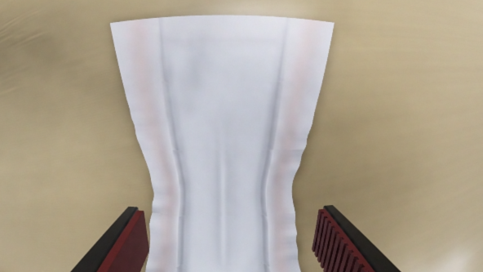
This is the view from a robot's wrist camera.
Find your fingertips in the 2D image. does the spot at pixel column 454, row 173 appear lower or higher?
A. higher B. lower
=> A.
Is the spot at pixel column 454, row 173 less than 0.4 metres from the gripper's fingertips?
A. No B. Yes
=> B.
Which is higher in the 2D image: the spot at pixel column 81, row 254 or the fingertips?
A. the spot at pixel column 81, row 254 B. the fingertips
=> B.
